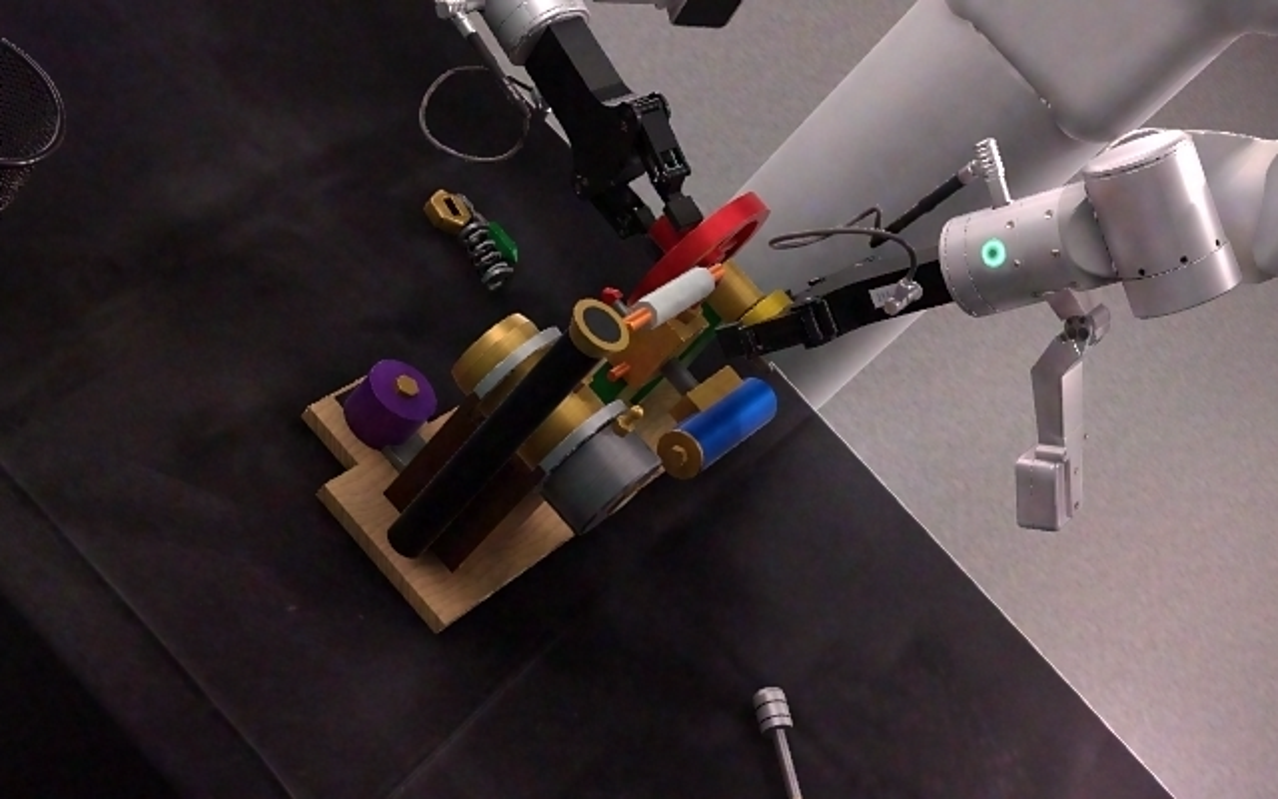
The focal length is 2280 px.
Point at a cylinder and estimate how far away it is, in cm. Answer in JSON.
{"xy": [713, 418], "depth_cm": 123.1}
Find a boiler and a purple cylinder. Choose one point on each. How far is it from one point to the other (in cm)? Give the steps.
Boiler: at (584, 506), depth ≈ 113.7 cm
Purple cylinder: at (402, 398), depth ≈ 120.3 cm
Gap across the image ≈ 11.1 cm
Depth gap = 120.3 − 113.7 = 6.6 cm
Distance = √(gap across the image² + depth gap²) = √(11.1² + 6.6²) = 12.9 cm
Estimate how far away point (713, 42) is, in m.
3.26
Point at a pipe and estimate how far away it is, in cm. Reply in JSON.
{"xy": [685, 310], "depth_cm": 123.1}
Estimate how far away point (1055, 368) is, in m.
1.22
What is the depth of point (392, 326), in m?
1.30
